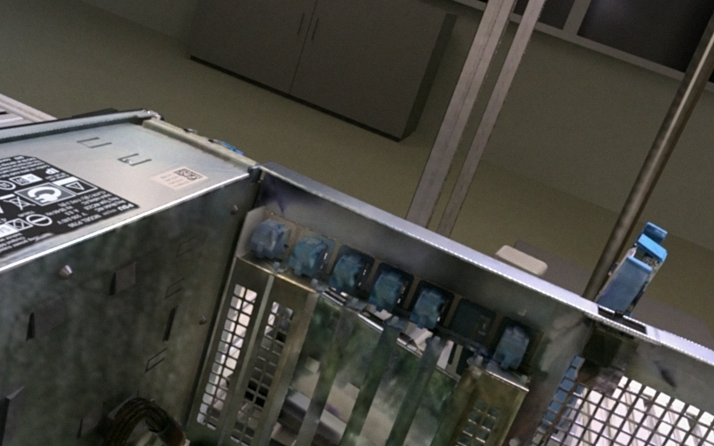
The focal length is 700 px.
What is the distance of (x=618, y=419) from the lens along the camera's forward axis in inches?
22.93

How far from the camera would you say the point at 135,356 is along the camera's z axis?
283 mm

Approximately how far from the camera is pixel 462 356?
1.061 ft

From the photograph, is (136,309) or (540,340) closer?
(136,309)

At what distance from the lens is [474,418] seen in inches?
15.00

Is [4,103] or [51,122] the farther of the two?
[4,103]

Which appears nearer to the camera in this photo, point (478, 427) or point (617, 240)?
point (478, 427)

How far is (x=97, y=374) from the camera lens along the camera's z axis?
259mm

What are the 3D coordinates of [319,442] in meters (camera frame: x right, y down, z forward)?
(-0.022, 0.133, 0.421)

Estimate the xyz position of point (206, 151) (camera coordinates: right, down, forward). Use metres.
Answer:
(-0.070, -0.033, 0.324)

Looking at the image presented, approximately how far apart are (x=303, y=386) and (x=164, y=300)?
0.557 feet

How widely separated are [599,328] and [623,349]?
1.3 centimetres

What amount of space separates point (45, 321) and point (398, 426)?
0.563ft

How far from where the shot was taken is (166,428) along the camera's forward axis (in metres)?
0.30

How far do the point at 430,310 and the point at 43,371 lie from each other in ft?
0.52

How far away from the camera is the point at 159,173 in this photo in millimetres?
281

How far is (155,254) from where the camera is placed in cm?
26.4
